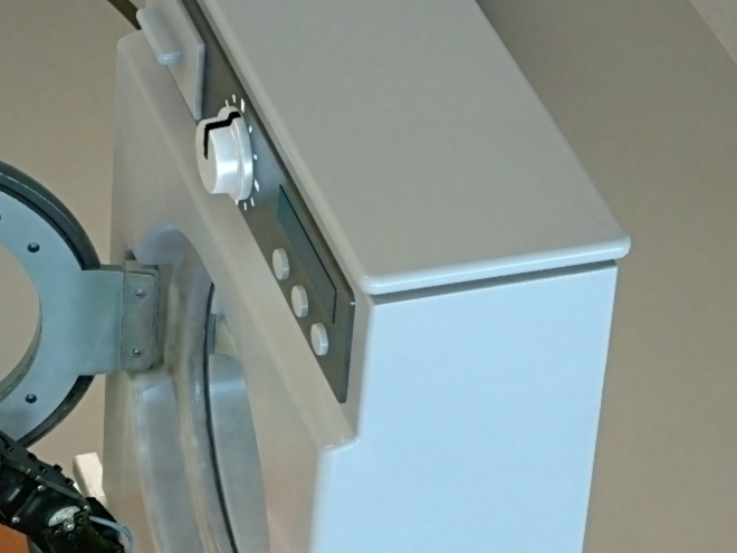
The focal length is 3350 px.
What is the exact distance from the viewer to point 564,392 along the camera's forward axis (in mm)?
1688

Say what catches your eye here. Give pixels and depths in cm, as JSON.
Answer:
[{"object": "washing machine dial", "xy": [214, 165], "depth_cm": 175.8}, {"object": "washing machine soap drawer", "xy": [175, 22], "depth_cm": 184.9}]

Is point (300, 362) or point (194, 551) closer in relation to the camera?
point (300, 362)

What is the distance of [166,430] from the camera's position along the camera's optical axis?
2.034 m

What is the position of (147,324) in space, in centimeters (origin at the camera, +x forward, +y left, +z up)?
(200.0, 13.2, -2.9)

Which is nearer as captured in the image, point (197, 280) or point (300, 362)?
point (300, 362)

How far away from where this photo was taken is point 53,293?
6.486ft

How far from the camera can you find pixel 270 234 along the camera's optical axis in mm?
1744

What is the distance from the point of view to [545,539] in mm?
1750

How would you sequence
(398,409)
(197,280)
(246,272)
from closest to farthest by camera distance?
(398,409), (246,272), (197,280)

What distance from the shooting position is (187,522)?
6.654 ft

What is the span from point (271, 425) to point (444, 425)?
110 mm

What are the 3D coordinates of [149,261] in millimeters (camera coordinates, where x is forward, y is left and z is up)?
(1967, 129, 9)

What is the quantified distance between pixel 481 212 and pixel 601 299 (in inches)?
2.88

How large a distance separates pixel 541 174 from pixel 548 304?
0.077 metres

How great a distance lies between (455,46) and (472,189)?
0.129 metres

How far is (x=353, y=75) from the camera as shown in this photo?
174.6 centimetres

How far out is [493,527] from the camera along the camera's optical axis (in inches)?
68.16
